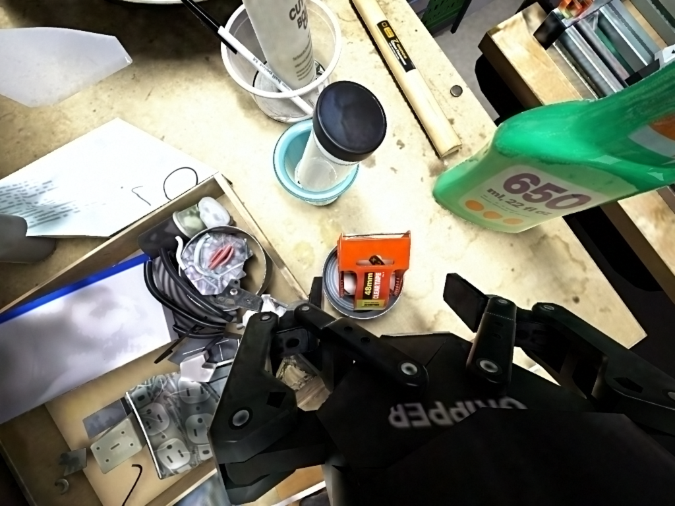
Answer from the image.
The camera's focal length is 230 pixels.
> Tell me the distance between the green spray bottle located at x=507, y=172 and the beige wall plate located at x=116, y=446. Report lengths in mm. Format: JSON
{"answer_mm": 416}
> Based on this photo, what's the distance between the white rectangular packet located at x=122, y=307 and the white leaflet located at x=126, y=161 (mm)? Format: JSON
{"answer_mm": 160}
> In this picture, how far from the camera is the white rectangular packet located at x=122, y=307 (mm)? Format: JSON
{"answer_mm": 220}
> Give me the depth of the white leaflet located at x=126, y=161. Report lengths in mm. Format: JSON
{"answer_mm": 254}
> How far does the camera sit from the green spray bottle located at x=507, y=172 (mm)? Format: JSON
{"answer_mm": 185}
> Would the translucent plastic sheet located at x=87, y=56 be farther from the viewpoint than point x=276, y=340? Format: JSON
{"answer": true}
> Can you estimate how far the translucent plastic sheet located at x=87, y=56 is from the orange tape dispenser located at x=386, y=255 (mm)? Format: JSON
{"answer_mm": 425}
